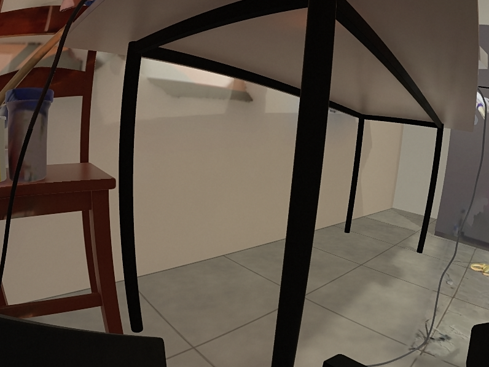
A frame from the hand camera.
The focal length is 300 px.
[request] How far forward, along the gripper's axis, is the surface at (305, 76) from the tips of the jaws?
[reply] 0.268 m
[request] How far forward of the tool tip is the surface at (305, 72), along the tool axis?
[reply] 0.267 m
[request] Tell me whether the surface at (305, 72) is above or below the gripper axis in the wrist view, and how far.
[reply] up by 0.226 m
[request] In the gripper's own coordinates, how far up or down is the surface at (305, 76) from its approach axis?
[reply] up by 0.220 m
